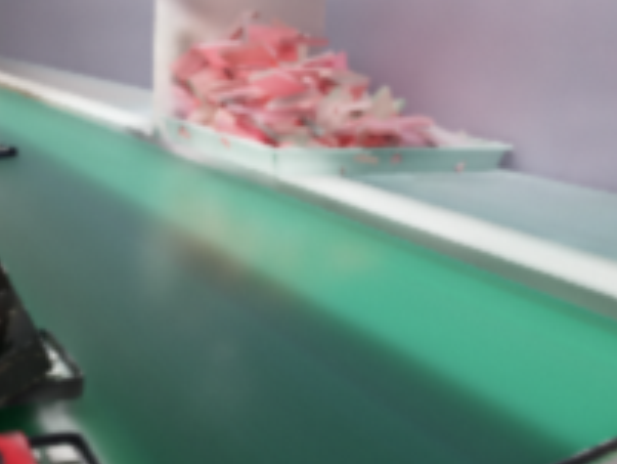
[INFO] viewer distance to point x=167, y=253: 49 cm
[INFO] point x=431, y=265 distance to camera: 52 cm
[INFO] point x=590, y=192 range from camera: 77 cm
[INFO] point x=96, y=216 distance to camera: 57 cm
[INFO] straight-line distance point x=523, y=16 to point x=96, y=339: 61 cm
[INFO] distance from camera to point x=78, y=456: 24 cm
